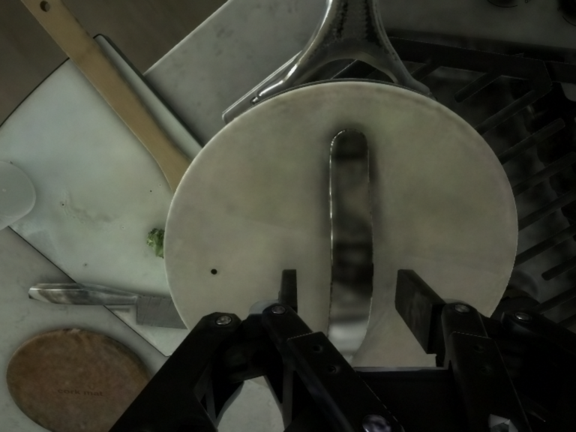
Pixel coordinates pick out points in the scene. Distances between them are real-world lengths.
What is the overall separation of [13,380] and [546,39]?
68.5 cm

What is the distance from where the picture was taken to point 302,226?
184 millimetres

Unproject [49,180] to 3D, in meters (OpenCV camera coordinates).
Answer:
(-0.237, -0.035, 0.338)

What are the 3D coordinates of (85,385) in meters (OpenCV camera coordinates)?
(-0.257, 0.215, 0.432)

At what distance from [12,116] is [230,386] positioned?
34.4cm

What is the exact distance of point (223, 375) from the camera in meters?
0.114

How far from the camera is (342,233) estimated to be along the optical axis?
161 mm

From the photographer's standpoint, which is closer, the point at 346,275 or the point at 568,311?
the point at 346,275

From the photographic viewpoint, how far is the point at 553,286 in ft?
1.394

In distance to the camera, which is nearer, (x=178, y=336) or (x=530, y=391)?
(x=530, y=391)

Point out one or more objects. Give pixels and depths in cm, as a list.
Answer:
- wooden spatula (60, 23): 28.3 cm
- knife (155, 312): 38.9 cm
- hob grate (560, 174): 32.4 cm

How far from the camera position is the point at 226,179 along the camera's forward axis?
17.5 cm

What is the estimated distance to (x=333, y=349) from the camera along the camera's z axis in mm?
93

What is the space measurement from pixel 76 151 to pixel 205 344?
30.6 cm

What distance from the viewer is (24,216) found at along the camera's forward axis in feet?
1.152

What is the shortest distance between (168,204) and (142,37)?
1044 mm

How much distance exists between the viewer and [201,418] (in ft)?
0.250

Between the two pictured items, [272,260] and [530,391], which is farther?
[272,260]
